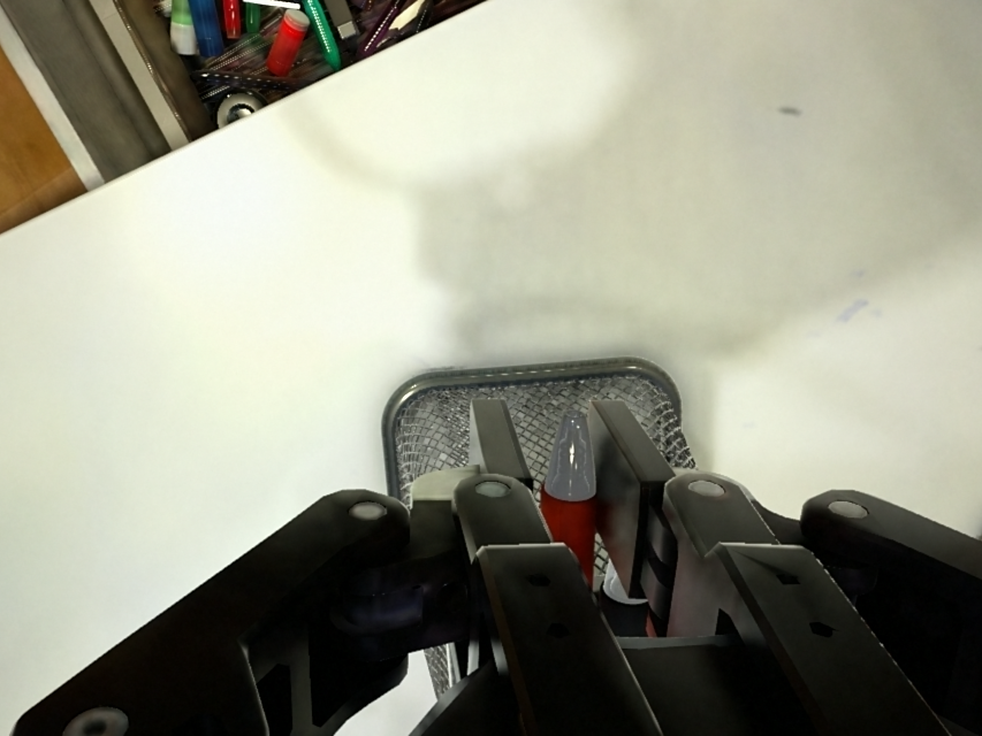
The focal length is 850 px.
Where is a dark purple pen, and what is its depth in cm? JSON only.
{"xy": [377, 31], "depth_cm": 54.0}
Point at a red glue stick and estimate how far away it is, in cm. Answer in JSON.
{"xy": [283, 62], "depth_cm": 55.0}
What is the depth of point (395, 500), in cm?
12.0
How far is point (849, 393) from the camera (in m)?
0.286
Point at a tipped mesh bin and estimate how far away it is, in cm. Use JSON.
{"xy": [450, 382], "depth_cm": 27.1}
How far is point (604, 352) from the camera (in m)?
0.278
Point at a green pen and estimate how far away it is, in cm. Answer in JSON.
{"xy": [329, 46], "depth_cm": 53.5}
